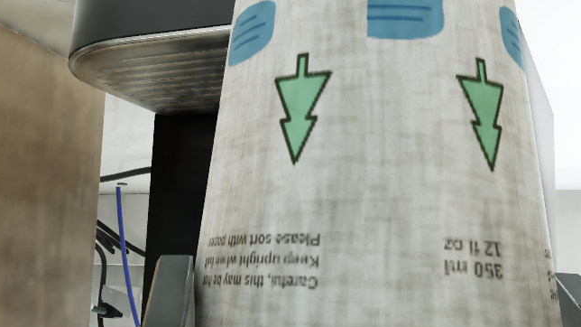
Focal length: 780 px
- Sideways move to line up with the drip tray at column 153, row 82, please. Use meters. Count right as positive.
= -0.063
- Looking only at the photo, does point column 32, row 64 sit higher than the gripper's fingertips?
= yes
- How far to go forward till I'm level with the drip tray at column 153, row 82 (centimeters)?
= 21.5
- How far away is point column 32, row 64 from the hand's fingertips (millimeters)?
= 323
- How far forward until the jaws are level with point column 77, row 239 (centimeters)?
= 29.6
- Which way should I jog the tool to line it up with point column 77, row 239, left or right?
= left
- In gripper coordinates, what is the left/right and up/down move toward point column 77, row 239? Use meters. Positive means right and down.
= [-0.121, 0.115]
